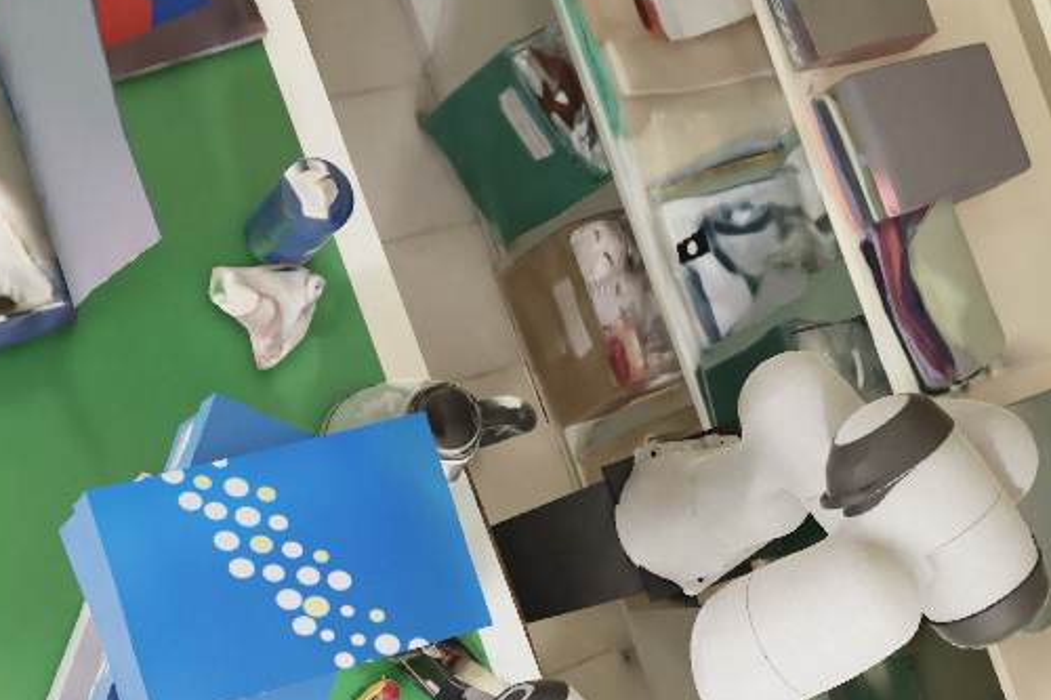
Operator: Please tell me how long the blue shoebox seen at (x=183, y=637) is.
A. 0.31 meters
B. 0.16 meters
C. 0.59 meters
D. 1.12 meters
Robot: A.
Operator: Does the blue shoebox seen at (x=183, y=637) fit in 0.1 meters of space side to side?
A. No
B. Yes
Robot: A.
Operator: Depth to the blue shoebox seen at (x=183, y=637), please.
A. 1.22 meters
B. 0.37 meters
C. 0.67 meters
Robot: A.
